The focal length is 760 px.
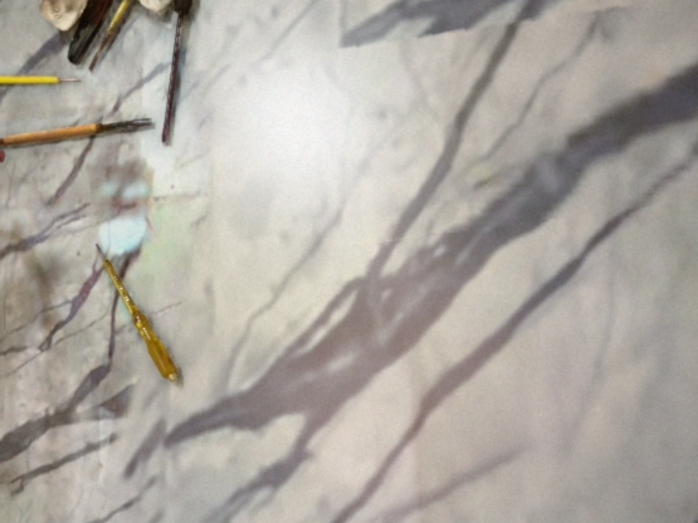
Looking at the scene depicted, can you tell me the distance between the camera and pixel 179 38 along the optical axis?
80.5 cm

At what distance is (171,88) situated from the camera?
2.613 feet

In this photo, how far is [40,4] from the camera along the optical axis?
83.9 cm

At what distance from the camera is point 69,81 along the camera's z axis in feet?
2.749
